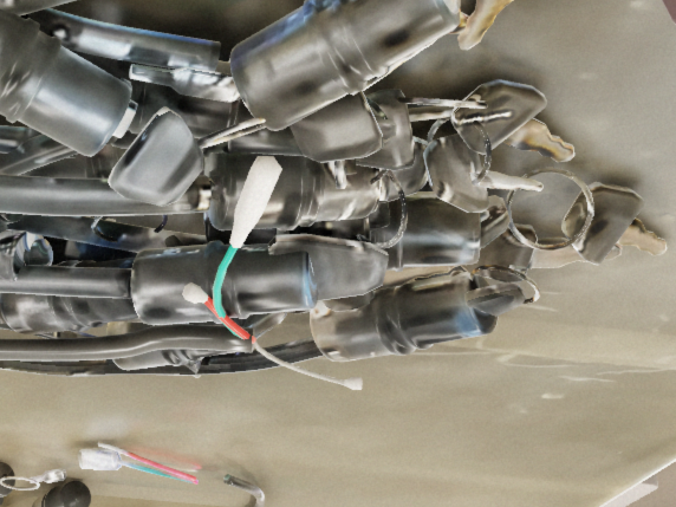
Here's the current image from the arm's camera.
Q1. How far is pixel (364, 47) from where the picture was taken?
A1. Its depth is about 26.4 cm.

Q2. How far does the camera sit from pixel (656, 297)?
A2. 45.1 cm or so.

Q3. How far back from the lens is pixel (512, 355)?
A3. I'd say 51.1 cm.

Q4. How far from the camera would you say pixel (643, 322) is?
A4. Roughly 47.3 cm.

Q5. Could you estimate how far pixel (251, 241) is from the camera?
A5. It's roughly 35.3 cm from the lens.

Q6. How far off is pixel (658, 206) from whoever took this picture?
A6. 38.7 cm.

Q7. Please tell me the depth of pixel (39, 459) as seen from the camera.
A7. I'd say 69.3 cm.

